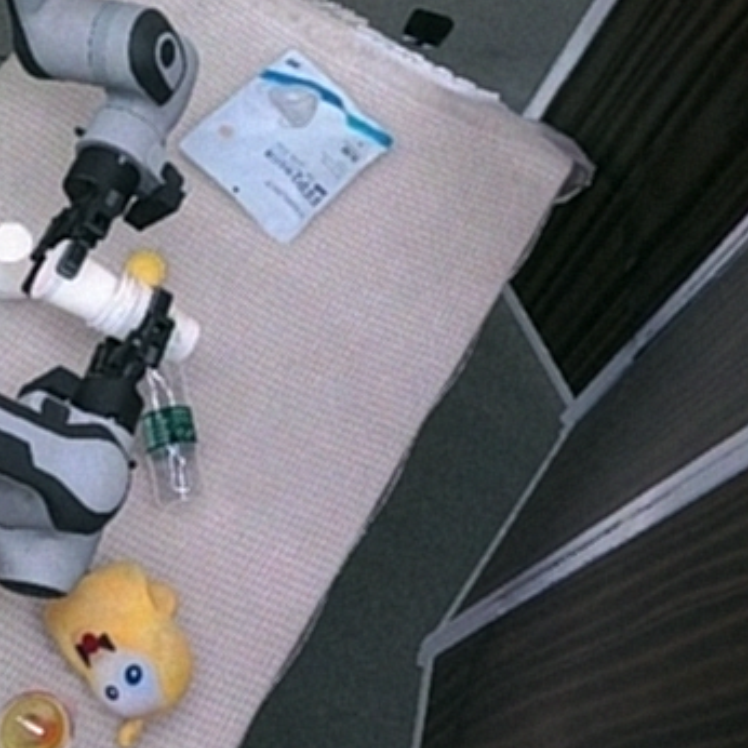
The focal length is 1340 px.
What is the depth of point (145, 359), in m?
1.363
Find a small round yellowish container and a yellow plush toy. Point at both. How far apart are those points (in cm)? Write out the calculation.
Small round yellowish container: at (39, 729), depth: about 136.5 cm
Yellow plush toy: at (139, 632), depth: about 139.3 cm
Gap in the image plane: about 13.3 cm
Depth gap = 139.3 - 136.5 = 2.8 cm
Distance = sqrt(gap in the image plane^2 + depth gap^2) = sqrt(13.3^2 + 2.8^2) = 13.6 cm
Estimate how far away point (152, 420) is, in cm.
153.6
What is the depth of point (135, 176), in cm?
146.3
